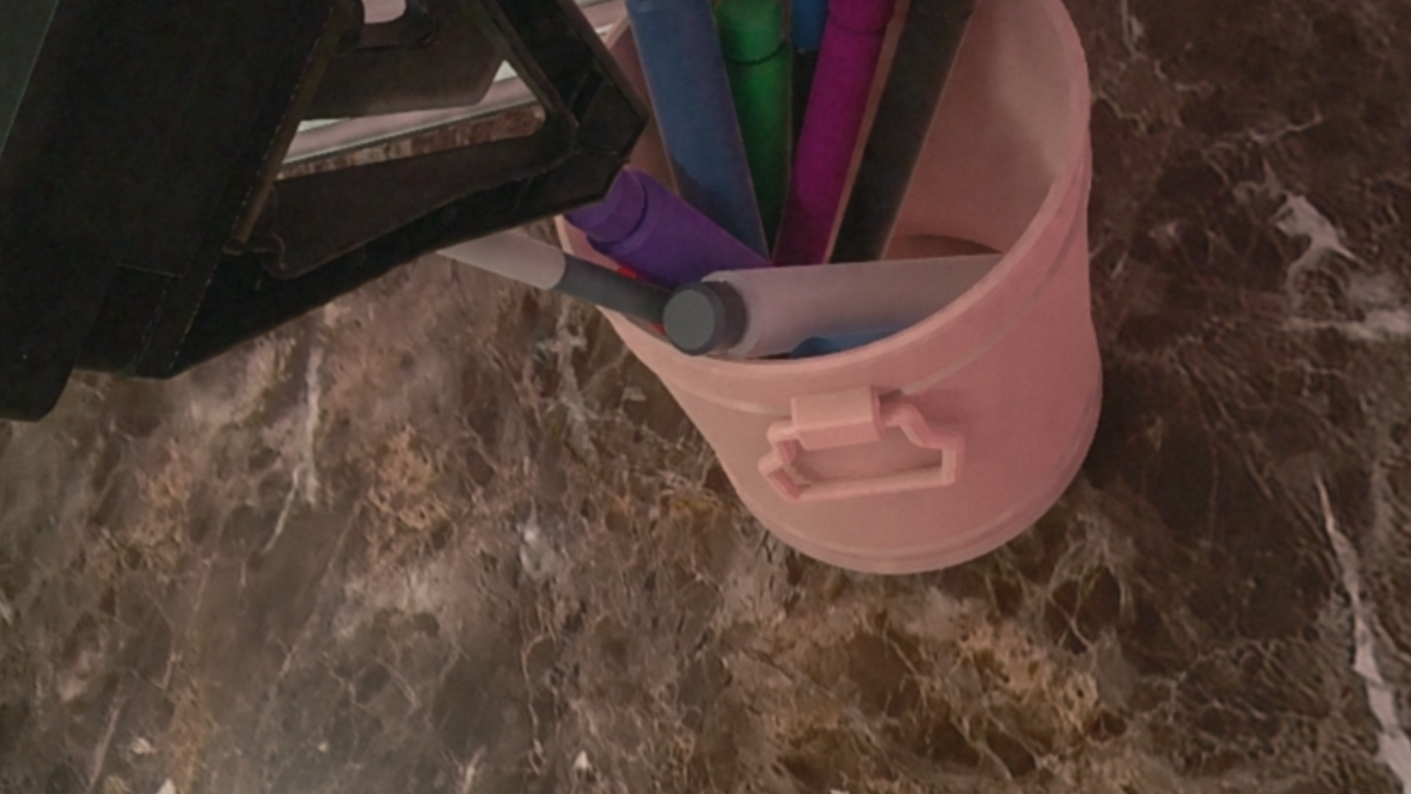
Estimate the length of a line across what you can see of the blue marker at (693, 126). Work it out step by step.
True size: about 1.4 cm
Edge pixels: (661, 134), (736, 116)
Size in pixels = sqrt((736 - 661)^2 + (134 - 116)^2) = 77 px
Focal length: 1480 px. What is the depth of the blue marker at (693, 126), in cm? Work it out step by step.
Distance from the camera = focal length * true size / size in pixels = 1480 * 1.4 / 77 = 26.9 cm
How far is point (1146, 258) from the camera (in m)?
0.342
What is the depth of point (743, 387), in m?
0.251
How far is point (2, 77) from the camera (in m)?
0.114
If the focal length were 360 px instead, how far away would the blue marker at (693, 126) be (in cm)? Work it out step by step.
Distance from the camera = focal length * true size / size in pixels = 360 * 1.4 / 77 = 6.5 cm
